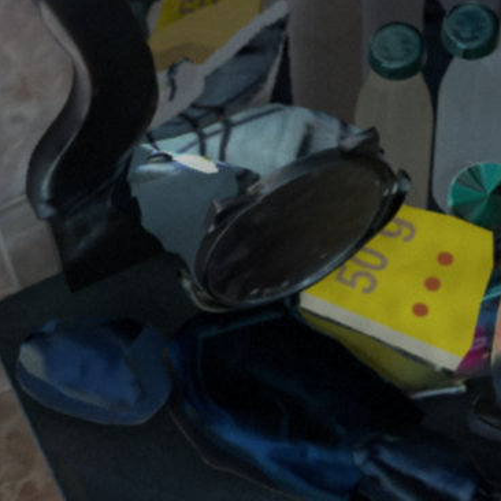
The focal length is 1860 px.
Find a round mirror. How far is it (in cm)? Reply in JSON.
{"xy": [293, 255], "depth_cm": 133.5}
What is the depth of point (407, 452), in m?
1.410
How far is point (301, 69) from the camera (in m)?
1.434
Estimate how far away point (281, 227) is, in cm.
129.5
